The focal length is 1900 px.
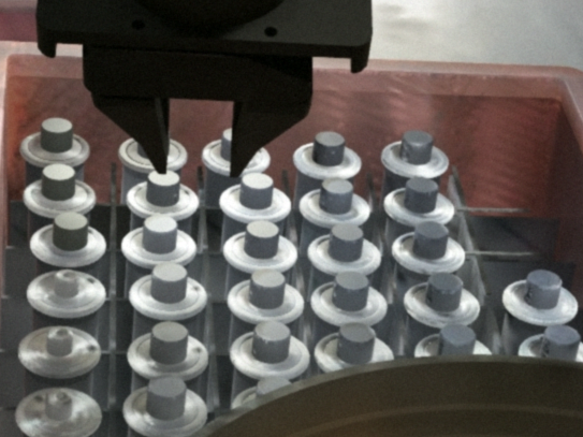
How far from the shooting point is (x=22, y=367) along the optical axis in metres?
0.786

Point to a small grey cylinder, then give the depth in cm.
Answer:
[76, 228], 81.4 cm

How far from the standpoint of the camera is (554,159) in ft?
3.071

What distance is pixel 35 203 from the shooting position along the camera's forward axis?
2.788 ft

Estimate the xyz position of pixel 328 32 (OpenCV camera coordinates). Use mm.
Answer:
(11, -56, 576)

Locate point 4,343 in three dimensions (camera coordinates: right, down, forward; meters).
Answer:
(-0.125, 0.054, 0.826)

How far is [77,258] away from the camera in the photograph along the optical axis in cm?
81.5

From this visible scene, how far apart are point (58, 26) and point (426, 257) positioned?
1.016ft

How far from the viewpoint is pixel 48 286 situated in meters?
0.795

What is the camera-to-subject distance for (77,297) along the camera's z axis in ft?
2.592

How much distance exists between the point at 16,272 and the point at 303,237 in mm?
133

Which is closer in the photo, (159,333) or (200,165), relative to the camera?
(159,333)

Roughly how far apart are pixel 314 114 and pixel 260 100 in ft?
1.089

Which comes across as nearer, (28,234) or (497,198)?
(28,234)

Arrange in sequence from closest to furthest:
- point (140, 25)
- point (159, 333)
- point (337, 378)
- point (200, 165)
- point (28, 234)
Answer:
point (337, 378) < point (140, 25) < point (159, 333) < point (28, 234) < point (200, 165)

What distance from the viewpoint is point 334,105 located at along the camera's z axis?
0.922m

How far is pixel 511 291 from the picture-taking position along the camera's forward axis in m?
0.825

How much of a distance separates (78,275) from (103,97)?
21.0cm
